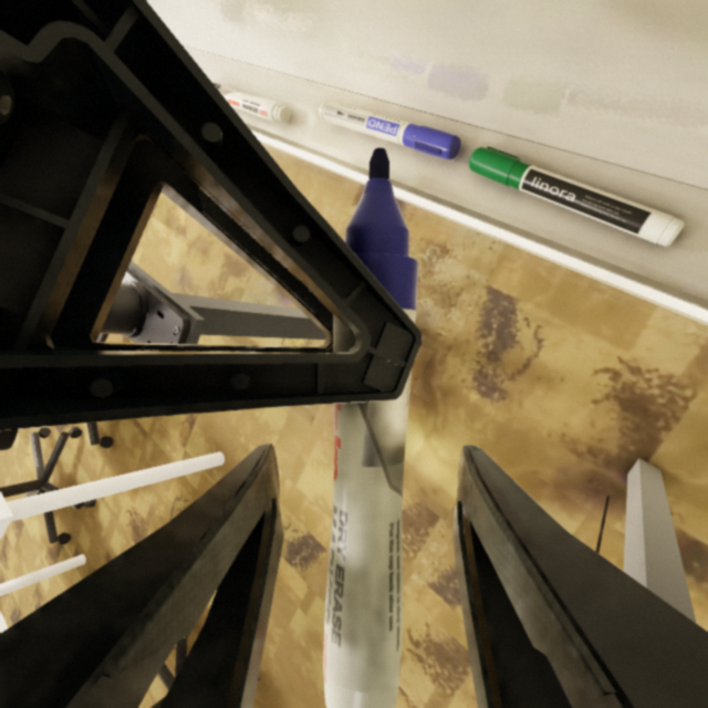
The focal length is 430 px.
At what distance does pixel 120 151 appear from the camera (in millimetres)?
62

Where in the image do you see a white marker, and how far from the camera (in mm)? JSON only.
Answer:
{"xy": [266, 106], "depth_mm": 397}

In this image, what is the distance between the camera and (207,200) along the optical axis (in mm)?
86

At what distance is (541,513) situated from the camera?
0.07 m

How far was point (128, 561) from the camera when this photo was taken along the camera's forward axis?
58 mm

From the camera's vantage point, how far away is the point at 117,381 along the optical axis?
0.203ft

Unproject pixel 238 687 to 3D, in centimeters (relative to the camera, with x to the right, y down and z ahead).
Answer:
(-2.1, 6.1, 7.9)

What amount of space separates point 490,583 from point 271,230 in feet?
0.25

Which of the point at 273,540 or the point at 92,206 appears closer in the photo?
the point at 92,206

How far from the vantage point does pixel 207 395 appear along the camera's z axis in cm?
7.1

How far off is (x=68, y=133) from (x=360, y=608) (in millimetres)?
94

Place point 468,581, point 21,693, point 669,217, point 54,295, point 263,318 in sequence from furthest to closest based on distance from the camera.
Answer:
1. point 263,318
2. point 669,217
3. point 468,581
4. point 54,295
5. point 21,693

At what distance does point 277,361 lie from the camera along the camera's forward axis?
2.75 inches

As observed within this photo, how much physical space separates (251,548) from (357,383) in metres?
0.04

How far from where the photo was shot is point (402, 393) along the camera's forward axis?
81 mm

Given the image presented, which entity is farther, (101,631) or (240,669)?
(240,669)

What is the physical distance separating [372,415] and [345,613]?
40 mm

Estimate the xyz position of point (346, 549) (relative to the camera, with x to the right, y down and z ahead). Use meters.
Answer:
(-0.001, 0.039, 0.085)
